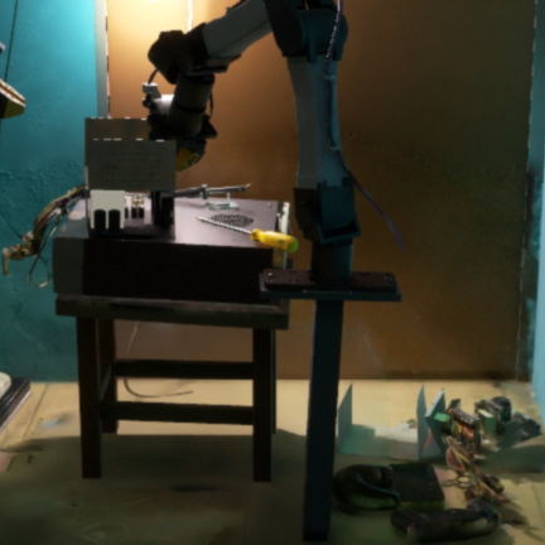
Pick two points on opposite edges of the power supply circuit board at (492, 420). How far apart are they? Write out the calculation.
Physical size ≈ 9.8 cm
Edge pixels: (486, 398), (502, 450)
Size in pixels = sqrt((502 - 486)^2 + (450 - 398)^2) = 54 px
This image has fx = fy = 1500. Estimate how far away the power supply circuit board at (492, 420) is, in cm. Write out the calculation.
Distance from the camera = focal length * physical size / size in pixels = 1500 * 9.8 / 54 = 272.2 cm
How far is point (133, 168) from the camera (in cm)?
242.2
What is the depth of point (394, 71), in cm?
287.8
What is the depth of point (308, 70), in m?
2.18
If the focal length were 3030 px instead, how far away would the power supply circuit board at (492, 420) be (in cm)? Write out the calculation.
Distance from the camera = focal length * physical size / size in pixels = 3030 * 9.8 / 54 = 549.9 cm
